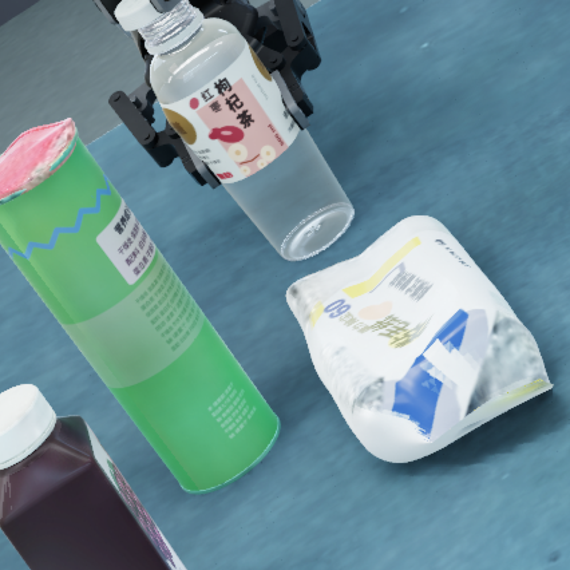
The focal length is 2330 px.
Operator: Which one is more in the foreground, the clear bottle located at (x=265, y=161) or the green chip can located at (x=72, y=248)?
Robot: the green chip can
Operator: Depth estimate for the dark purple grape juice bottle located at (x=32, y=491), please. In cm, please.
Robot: 107.3 centimeters
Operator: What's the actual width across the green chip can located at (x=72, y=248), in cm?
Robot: 6.5 centimeters
